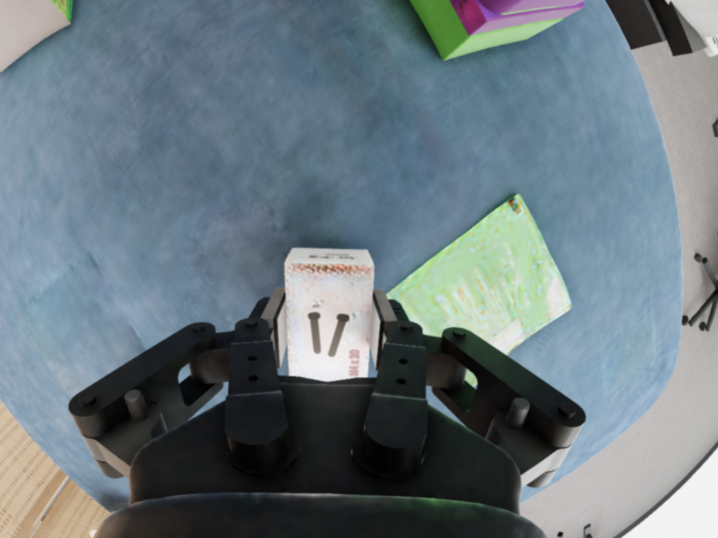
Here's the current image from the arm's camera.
Prompt: the depth at the green block at <448, 35>? Reply in plain English.
Response: I'd say 129 mm.

Prompt: between the small white box at <321, 291> and the spot at <108, 495> which is further from camera
Reply in plain English.
Response: The spot at <108, 495>, by depth.

Prompt: What distance is the spot at <294, 277> from the camera at? Reply in plain English.
Response: 131 mm from the camera.

Prompt: Checking: how far is the spot at <657, 147> from my camera right now? Reply in plain English.
Response: It's 173 mm away.

Prompt: distance the spot at <294, 277> and the green block at <448, 35>
Reply in plain English.
Response: Roughly 138 mm in a straight line.

Prompt: What's the depth of the spot at <252, 101> in this frame? Reply in plain English.
Response: Depth: 149 mm.

Prompt: I want to know how far the spot at <361, 44> is from the camera. Reply in plain English.
Response: I'd estimate 145 mm.

Prompt: How far does the camera sit from the spot at <282, 21>? Reply in plain English.
Response: That's 137 mm.

